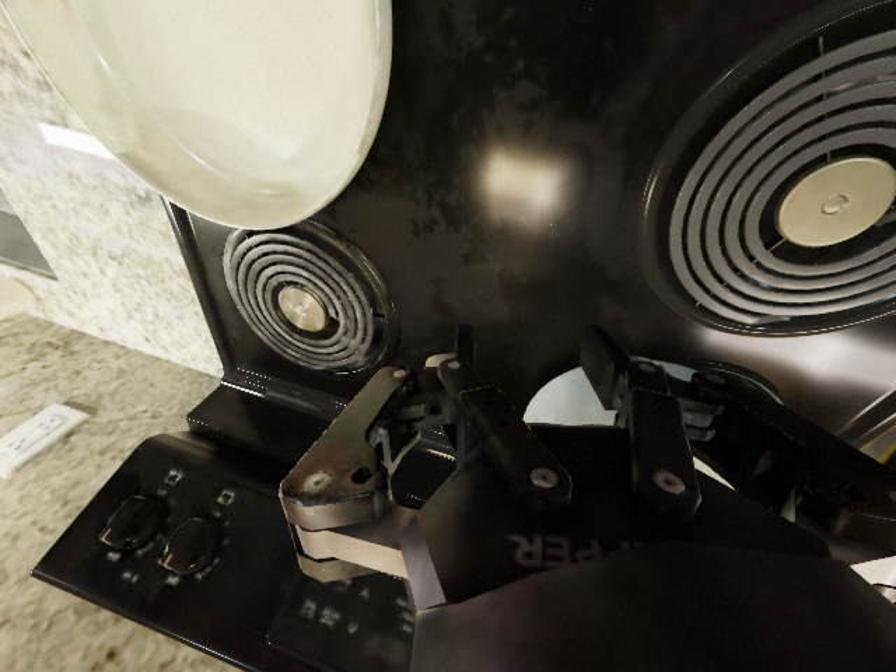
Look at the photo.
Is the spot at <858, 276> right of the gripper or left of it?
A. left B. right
B
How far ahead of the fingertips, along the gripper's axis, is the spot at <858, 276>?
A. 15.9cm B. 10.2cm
B
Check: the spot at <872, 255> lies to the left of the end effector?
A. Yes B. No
B
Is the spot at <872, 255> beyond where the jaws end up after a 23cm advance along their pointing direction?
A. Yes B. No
B
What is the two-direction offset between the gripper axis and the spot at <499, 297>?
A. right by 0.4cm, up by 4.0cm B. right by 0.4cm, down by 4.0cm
B
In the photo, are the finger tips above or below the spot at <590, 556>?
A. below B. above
B
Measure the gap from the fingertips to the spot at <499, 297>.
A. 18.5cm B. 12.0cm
A
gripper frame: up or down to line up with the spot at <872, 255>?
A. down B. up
B
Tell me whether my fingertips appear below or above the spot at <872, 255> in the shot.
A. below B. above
A
